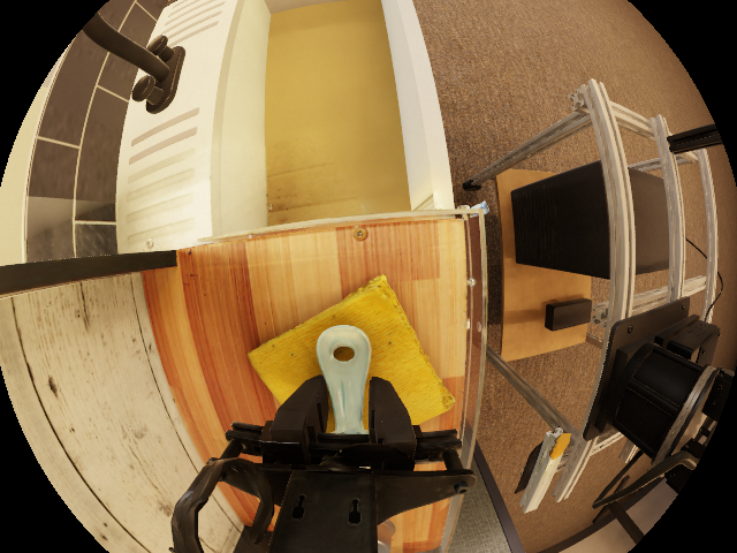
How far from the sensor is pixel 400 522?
0.183 m

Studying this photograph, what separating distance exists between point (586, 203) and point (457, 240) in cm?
28.3

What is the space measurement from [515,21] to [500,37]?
17.7cm

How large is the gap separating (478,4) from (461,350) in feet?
4.018

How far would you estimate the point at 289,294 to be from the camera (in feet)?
0.509

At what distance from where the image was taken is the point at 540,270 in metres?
0.501

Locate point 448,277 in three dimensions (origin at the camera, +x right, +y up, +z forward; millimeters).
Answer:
(48, 0, 152)

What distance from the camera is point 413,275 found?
15.2cm

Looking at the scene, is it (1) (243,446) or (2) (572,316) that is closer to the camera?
(1) (243,446)

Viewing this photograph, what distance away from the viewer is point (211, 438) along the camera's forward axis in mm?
173

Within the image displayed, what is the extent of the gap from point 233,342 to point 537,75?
110.0cm

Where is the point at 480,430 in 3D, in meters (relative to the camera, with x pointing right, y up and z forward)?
(0.389, -0.533, 0.739)

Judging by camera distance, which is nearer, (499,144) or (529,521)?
(499,144)

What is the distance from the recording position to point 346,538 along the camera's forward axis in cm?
4.2

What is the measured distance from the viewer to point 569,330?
517mm

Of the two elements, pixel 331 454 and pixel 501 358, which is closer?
pixel 331 454

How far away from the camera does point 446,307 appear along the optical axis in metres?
0.154
